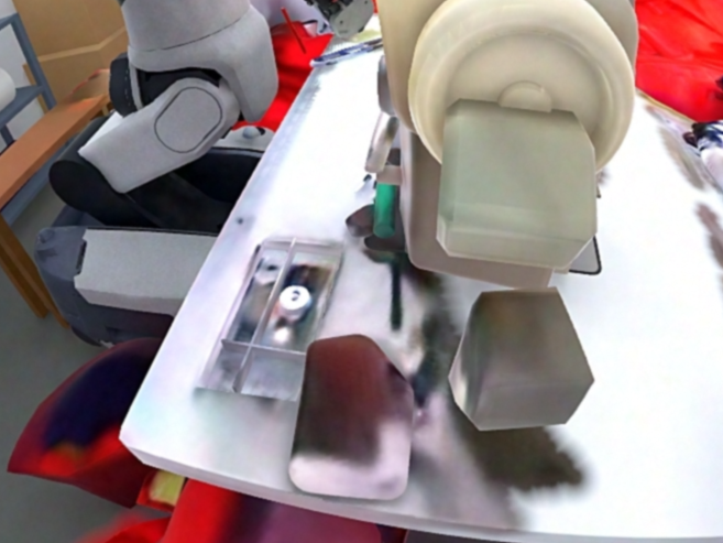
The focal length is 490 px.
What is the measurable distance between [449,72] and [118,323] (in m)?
0.974

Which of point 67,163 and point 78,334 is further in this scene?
point 78,334

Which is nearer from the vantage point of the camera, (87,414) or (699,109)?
(699,109)

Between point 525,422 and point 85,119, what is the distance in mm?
1312

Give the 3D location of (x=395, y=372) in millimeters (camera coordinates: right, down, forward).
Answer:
(20, 58, 279)

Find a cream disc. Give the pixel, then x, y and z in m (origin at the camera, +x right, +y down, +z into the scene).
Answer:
(516, 49), at (0.057, -0.078, 0.158)

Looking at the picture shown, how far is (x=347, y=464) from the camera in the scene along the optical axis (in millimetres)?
242

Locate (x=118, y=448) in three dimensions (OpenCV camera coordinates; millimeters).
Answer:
(-379, 285, 679)

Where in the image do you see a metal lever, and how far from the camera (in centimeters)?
(389, 126), 33.8 centimeters

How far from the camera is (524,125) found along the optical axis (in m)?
0.159

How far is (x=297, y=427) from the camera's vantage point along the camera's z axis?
259 millimetres

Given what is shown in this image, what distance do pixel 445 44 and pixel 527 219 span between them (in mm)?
65

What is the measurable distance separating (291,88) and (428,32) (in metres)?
1.708

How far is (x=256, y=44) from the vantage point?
753 mm

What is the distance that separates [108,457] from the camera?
67.8 centimetres

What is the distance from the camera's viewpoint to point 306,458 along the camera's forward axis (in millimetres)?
244

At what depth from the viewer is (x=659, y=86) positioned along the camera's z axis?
1.617ft

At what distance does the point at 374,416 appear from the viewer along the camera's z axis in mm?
260

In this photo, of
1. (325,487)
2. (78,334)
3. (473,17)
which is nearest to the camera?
(473,17)
